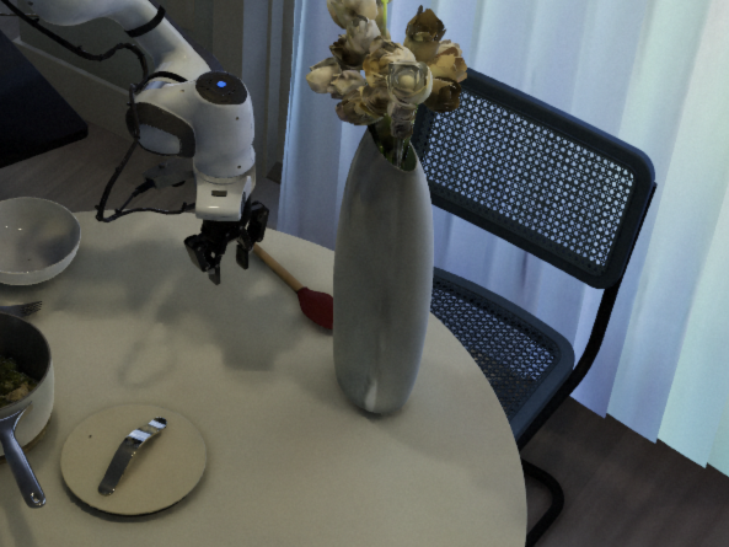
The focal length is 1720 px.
Depth reading at point (176, 144)? Answer in feet. 7.8 ft
Is the chair at (569, 261) farther from the camera than the cream round saucepan lid at (157, 459)? Answer yes or no. yes
Is it the flowers at (375, 106) or the white bowl at (32, 224) that's closer to the camera? the flowers
If I'm looking through this camera, how far away is the vase at (380, 346)? Answer in feet. 7.8 ft
